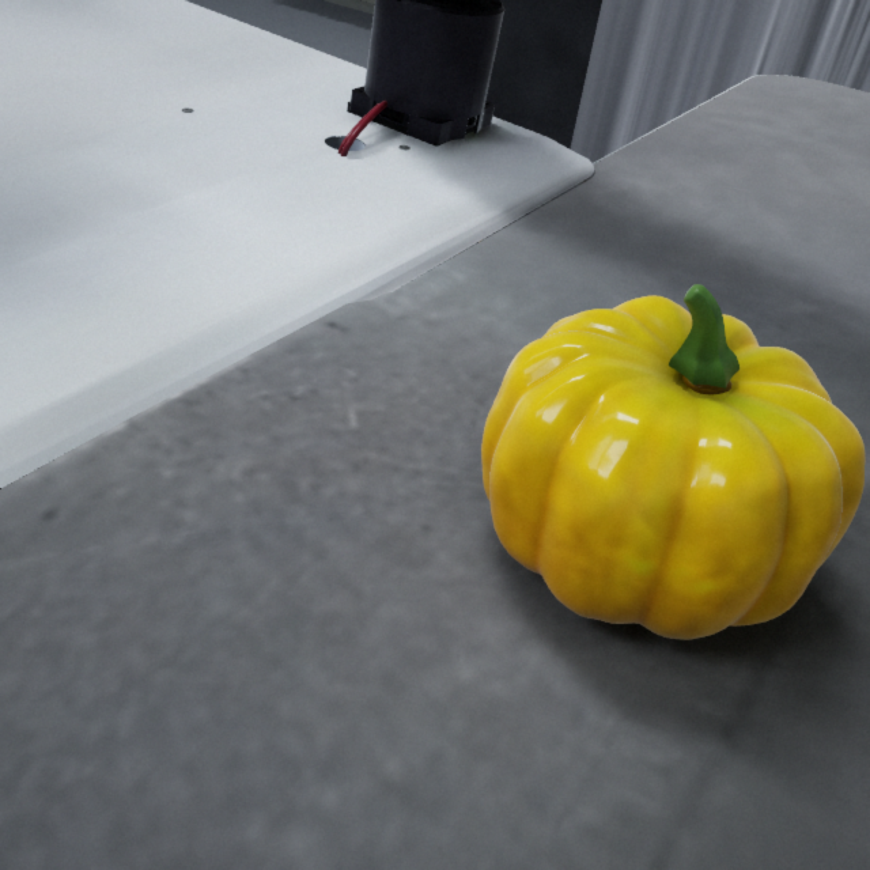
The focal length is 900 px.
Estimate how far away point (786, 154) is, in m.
0.512
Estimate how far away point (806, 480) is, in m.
0.174
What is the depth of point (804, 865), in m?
0.163
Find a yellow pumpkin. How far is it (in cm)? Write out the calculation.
Pixel: (702, 445)
Edges: (514, 358), (813, 576)
Size in the image = sqrt((813 - 514)^2 + (576 - 358)^2) = 370 px
Physical size: about 7.6 cm
Distance from the camera = focal length * physical size / size in the image = 900 * 7.6 / 370 = 18.5 cm
